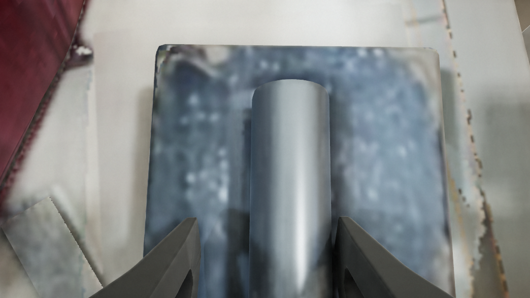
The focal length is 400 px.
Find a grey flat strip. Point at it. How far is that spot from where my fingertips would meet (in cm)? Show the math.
Where the fingertips would meet: pixel (268, 233), depth ≈ 11.8 cm
Grey flat strip: pixel (68, 270), depth ≈ 16.4 cm
Ahead = object depth - fingertip depth = 16.4 - 11.8 = 4.6 cm
Right of the fingertips ≈ -8.2 cm
Down from the fingertips ≈ 2.1 cm
Straight-line distance = √(ahead² + right² + down²) = √(4.6² + (-8.2)² + 2.1²) = 9.6 cm
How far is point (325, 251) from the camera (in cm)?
10.5
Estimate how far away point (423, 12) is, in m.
0.19
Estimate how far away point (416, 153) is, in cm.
13.2
